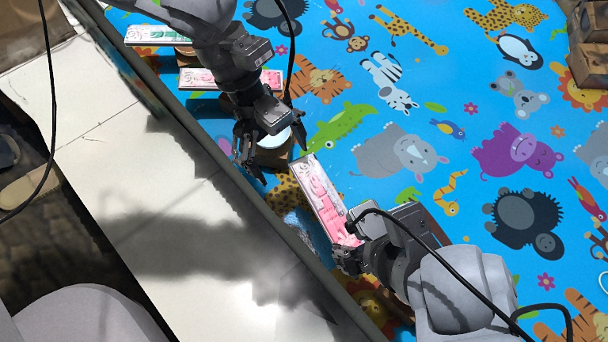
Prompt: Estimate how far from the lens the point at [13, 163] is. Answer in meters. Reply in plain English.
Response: Looking through the camera, the point at [13, 163] is about 1.415 metres away.

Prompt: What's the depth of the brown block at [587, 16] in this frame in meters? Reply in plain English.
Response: From where the picture was taken, the brown block at [587, 16] is about 1.050 metres away.

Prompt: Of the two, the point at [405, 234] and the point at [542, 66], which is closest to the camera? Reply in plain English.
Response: Checking the point at [405, 234] against the point at [542, 66], the one with less depth is the point at [405, 234].

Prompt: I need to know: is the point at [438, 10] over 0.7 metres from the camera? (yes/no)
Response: yes

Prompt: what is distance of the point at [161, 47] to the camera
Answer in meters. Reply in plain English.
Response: The point at [161, 47] appears at a camera distance of 1.086 metres.

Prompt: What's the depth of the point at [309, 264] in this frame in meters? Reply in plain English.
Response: The z-distance from the camera to the point at [309, 264] is 1.050 metres.

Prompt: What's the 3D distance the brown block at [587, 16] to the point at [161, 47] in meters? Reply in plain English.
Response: Measured point to point, the brown block at [587, 16] and the point at [161, 47] are 0.955 metres apart.

